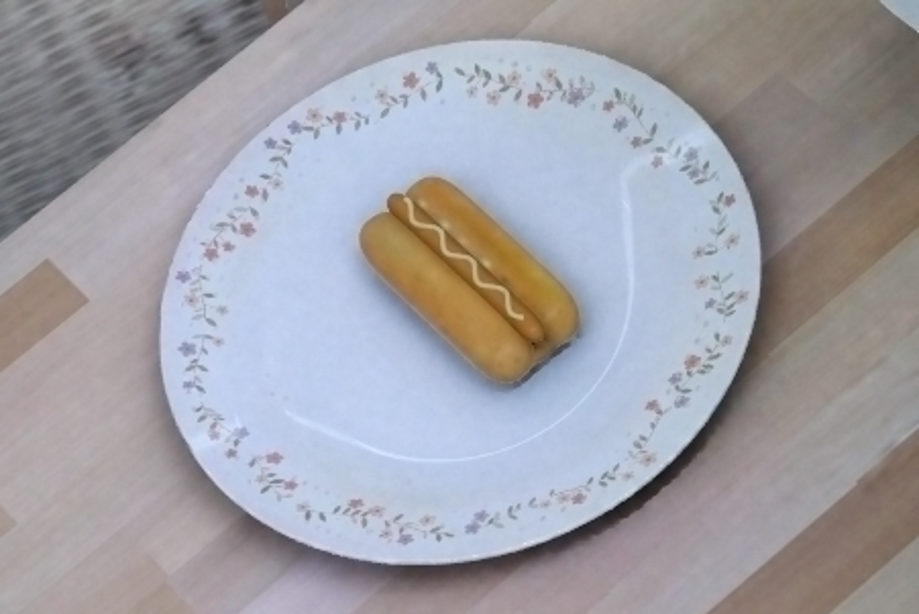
gripper opening for the toy hot dog = 0.05 m
camera-to-toy hot dog distance = 1.27 m
